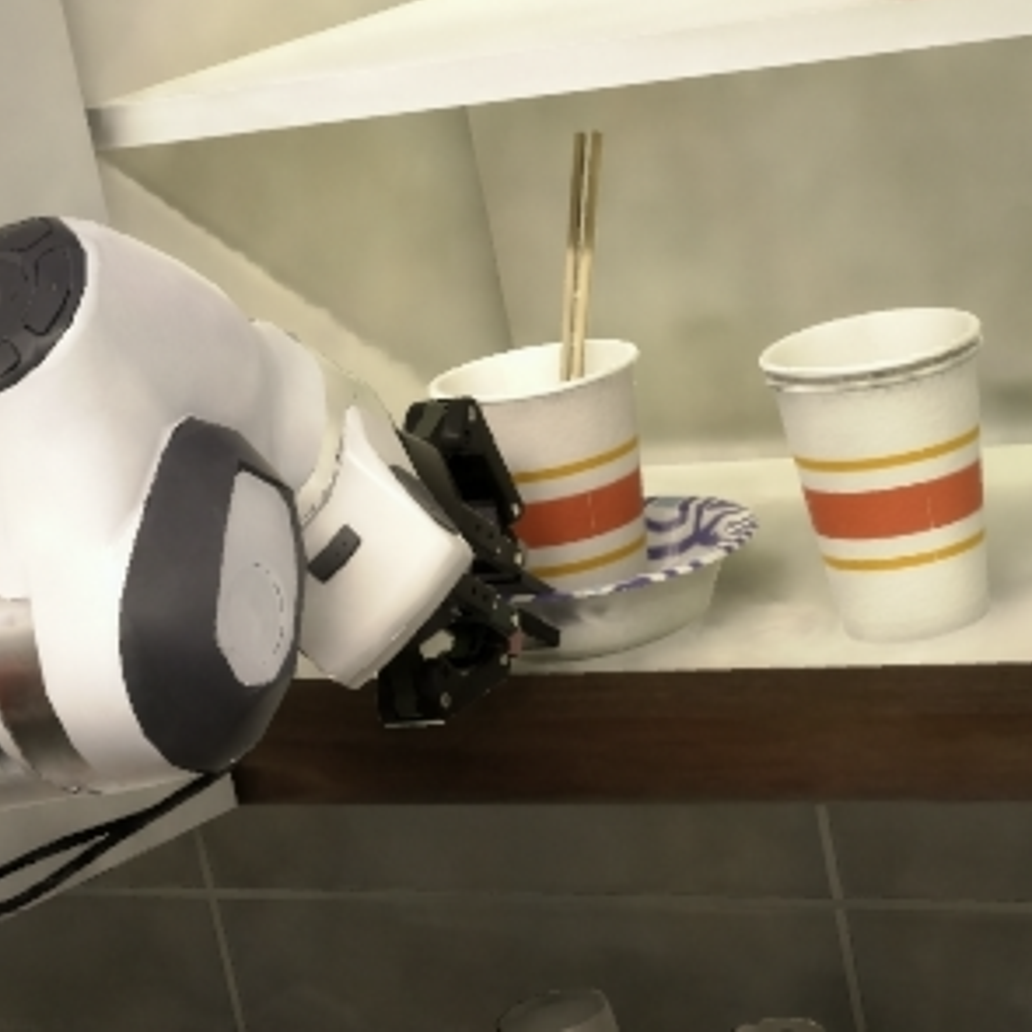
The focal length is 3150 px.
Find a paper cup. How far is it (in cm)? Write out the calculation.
Position in the image: (914, 519)
Edge pixels: (808, 511), (982, 483)
Size in the image = √((982 - 808)² + (511 - 483)²) = 176 px
Real size ≈ 6.9 cm
Depth = focal length × real size / size in the image = 3150 × 6.9 / 176 = 123.5 cm
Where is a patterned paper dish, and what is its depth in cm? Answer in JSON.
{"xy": [680, 526], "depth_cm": 136.5}
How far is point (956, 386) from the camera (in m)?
1.213
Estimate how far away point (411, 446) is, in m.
1.146
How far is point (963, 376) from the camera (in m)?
1.216
